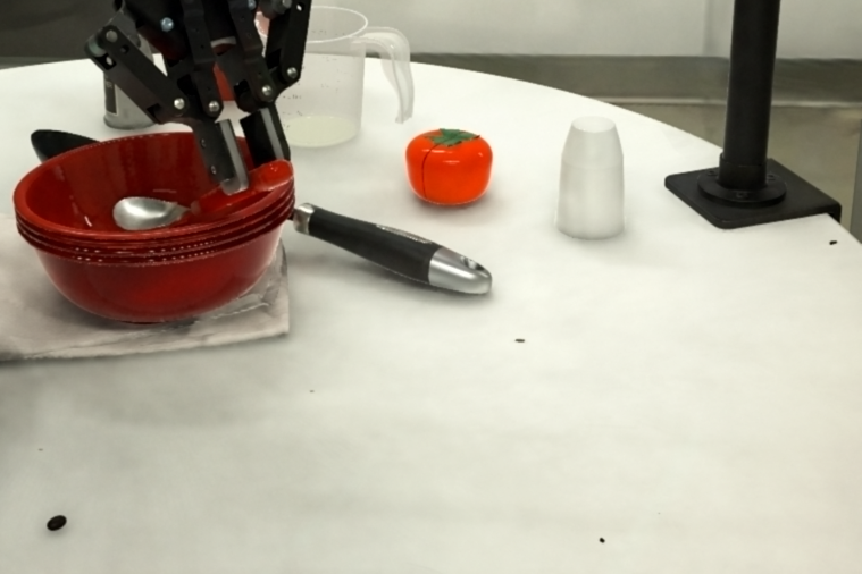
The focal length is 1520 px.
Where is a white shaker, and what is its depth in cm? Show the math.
Pixel: (597, 208)
Edge pixels: (589, 115), (589, 240)
Span in the image = 240 - 115 = 125 px
Real span ≈ 7.8 cm
Distance = focal length * real span / span in the image = 1520 * 7.8 / 125 = 94.8 cm
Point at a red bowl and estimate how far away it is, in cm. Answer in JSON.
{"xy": [247, 222], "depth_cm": 83.1}
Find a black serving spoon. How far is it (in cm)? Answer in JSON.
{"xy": [312, 221], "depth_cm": 93.3}
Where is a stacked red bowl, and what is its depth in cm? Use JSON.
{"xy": [279, 210], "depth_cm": 85.7}
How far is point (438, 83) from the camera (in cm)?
122.1
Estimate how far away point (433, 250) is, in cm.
90.0
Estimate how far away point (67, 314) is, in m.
0.885
